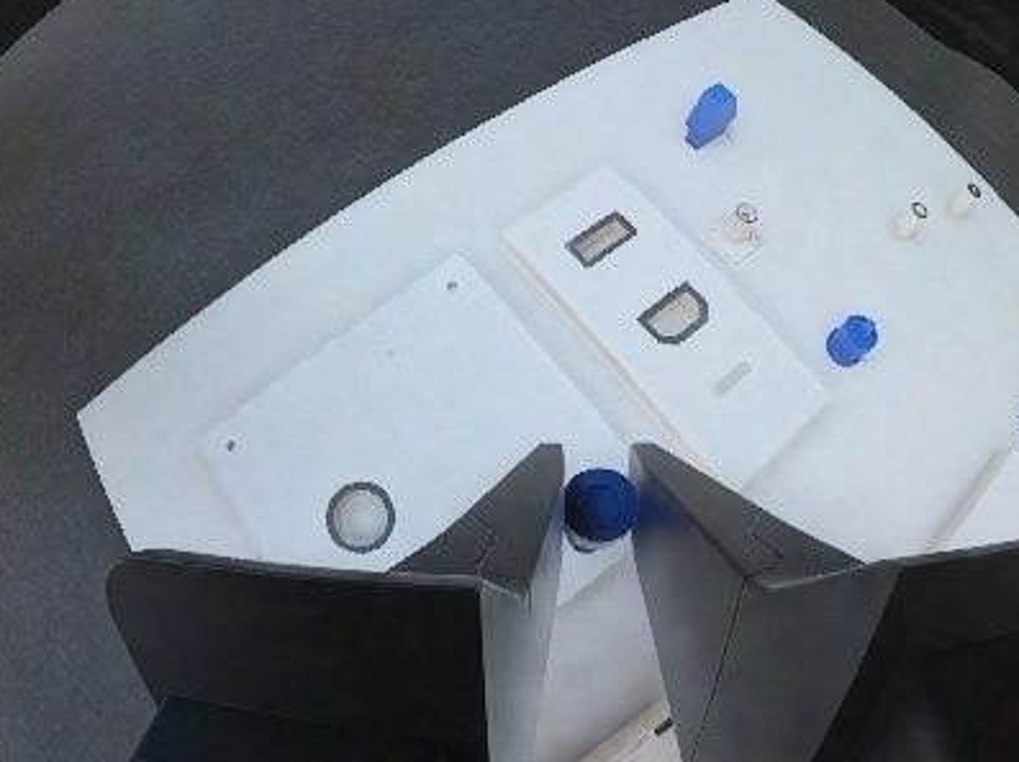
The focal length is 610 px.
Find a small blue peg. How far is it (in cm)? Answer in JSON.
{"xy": [612, 499], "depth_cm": 10.2}
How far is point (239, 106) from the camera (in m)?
0.255
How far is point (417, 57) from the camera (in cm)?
25.9
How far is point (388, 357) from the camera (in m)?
0.192
